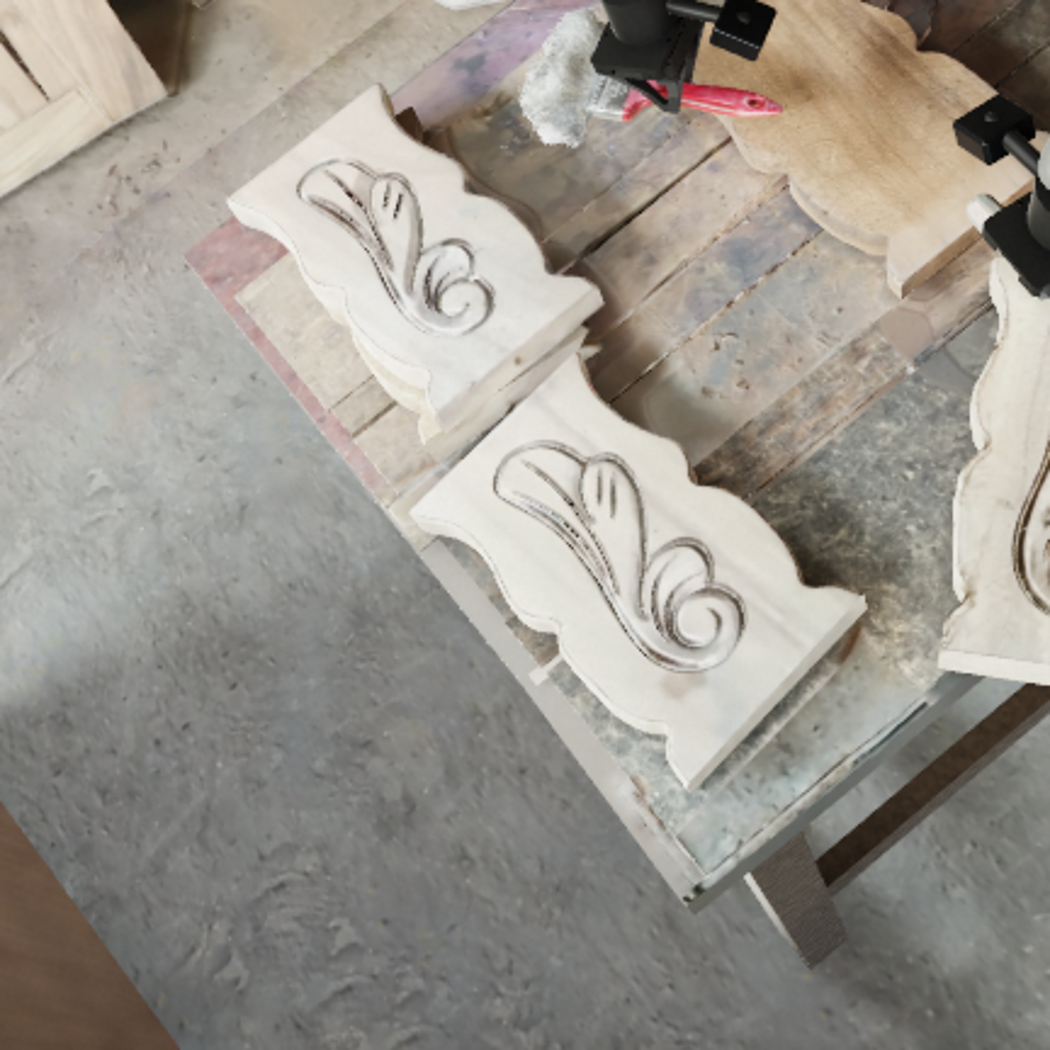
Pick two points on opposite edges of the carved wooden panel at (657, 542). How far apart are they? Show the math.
Physical span ≈ 17.4 cm
Edge pixels: (559, 642), (714, 486)
Apparent span = √((714 − 559)² + (642 − 486)²) = 220 px
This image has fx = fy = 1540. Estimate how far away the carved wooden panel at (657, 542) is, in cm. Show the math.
Distance from the camera = focal length × physical span / apparent span = 1540 × 17.4 / 220 = 121.8 cm
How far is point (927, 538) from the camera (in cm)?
119.8
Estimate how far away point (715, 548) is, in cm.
119.7
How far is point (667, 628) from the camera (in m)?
1.186
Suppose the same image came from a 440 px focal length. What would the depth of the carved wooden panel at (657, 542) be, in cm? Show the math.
Distance from the camera = focal length × physical span / apparent span = 440 × 17.4 / 220 = 34.8 cm
